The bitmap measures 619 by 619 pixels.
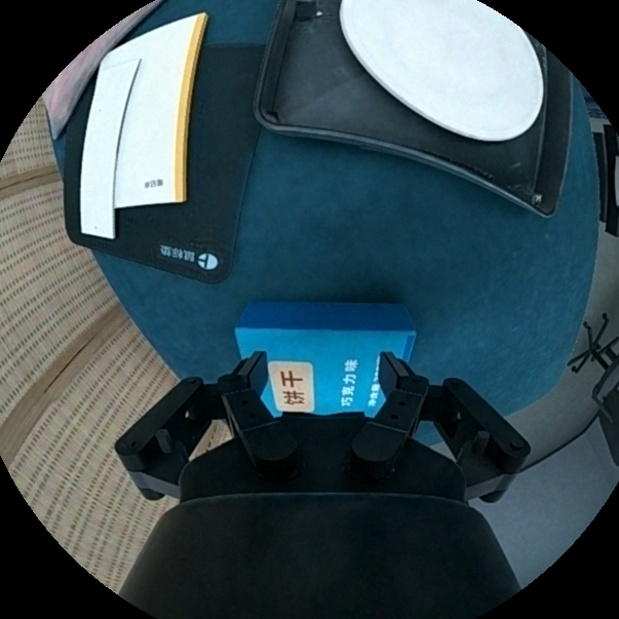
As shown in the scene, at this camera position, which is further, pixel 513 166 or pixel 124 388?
pixel 124 388

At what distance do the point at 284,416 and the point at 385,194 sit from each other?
0.190 metres

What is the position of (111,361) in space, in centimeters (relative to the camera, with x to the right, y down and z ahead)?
(-53.1, 13.9, 47.9)

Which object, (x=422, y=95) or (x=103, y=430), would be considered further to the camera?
(x=103, y=430)

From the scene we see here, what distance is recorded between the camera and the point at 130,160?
16.4 centimetres

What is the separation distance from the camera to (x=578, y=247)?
0.557ft

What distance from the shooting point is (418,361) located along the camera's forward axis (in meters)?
0.283

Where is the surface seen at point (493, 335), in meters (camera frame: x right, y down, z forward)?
(0.245, 0.035, 0.254)

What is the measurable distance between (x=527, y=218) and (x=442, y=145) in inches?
5.18

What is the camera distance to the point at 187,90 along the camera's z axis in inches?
5.18

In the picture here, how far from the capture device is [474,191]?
0.562 ft

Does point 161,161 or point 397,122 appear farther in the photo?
point 161,161

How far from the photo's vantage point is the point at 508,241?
190 millimetres

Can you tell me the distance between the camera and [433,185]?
0.577 feet

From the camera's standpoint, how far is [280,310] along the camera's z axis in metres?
0.233

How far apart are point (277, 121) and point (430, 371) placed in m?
0.330

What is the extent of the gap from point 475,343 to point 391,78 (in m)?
0.310
